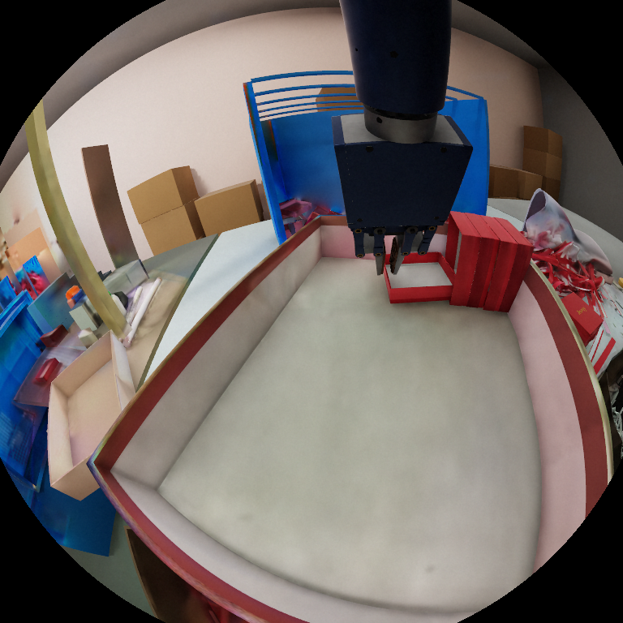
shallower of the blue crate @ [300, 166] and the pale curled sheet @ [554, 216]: the pale curled sheet
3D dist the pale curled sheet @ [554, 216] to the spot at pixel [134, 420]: 834 mm
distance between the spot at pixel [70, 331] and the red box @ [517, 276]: 1295 mm
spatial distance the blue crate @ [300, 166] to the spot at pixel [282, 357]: 739 mm
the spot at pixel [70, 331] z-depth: 613 mm
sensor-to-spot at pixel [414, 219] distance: 161 mm
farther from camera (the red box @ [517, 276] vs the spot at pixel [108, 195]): the spot at pixel [108, 195]
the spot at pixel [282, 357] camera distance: 233 mm
